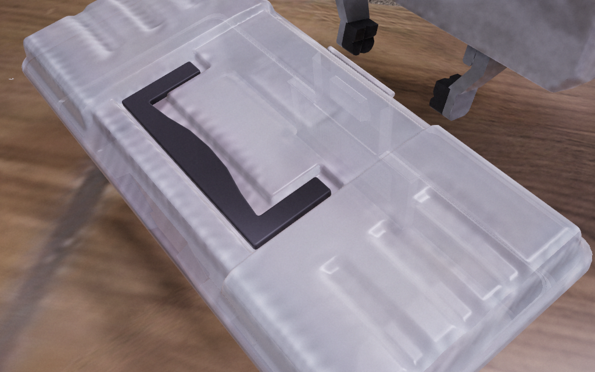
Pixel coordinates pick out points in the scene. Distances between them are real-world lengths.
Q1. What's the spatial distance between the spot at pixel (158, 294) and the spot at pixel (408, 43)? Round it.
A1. 26 cm

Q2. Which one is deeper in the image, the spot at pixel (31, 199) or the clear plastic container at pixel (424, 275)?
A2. the spot at pixel (31, 199)

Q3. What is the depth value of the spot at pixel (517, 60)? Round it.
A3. 28 cm

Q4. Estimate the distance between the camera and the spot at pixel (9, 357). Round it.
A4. 36 cm

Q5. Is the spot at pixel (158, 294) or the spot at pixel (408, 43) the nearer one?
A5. the spot at pixel (158, 294)

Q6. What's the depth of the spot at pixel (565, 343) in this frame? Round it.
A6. 33 cm

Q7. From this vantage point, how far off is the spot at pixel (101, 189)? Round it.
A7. 42 cm

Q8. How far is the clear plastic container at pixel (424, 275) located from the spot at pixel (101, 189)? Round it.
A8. 25 cm

